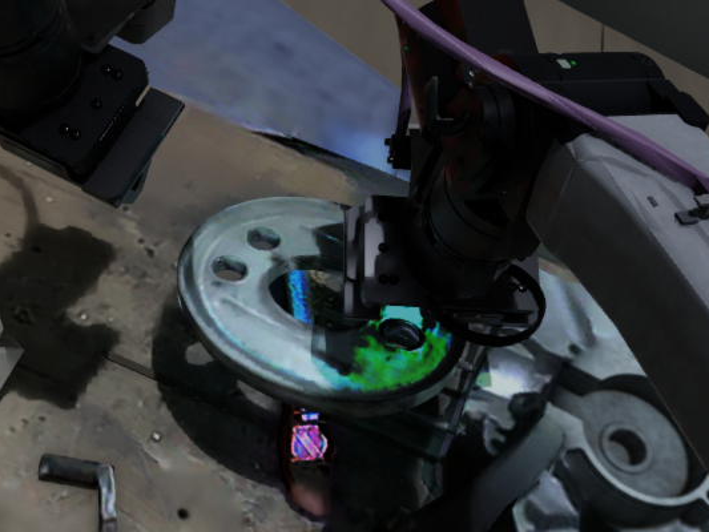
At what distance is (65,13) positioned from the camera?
0.431 m

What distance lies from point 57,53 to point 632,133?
0.255m

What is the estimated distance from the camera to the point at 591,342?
67.5cm

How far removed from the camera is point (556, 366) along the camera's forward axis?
0.655m

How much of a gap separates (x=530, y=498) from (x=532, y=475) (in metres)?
0.016

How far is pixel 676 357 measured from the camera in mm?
317

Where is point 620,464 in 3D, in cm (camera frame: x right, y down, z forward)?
(17.3, 12.9, 62.4)

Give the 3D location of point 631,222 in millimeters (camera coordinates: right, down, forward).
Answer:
(96, -15, 333)

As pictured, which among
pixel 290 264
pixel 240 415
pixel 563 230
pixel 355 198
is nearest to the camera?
pixel 563 230

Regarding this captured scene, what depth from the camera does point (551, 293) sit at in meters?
0.694

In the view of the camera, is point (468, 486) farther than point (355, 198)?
No

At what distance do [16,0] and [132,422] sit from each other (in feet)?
1.201

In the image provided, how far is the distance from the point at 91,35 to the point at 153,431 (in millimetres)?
309

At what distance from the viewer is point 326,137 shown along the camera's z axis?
112.7 centimetres

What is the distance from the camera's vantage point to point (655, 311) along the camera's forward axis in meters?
0.325

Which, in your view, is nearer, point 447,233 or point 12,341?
point 447,233

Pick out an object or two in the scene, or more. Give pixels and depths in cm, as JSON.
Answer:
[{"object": "wire brush", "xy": [311, 487], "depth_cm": 66.0}, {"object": "long thin strip", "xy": [160, 378], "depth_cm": 70.0}, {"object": "round grey metal plate", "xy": [303, 350], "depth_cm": 58.6}]

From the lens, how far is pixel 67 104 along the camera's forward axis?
0.465 meters
